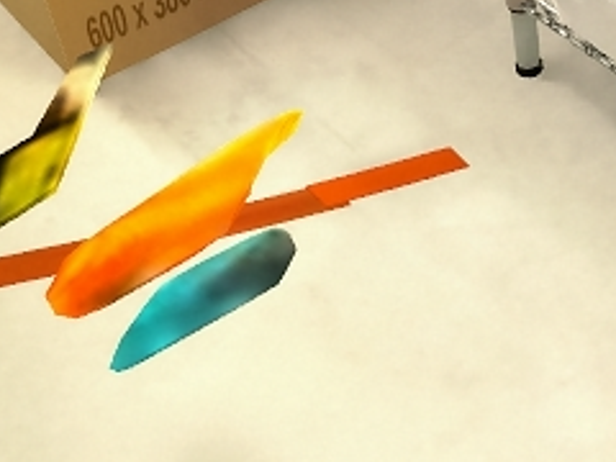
> In this picture, how far from the camera is point (355,383) in metres?
1.83m
> In this picture, how far from the camera is point (219,401) in metres?
1.84m
> In this picture, how far from the camera is point (501,234) in metres?
1.92m
> In this picture, how far from the camera is point (14,224) in metres?
2.04m
> In this picture, how far from the camera is point (481,24) in metres?
2.14m
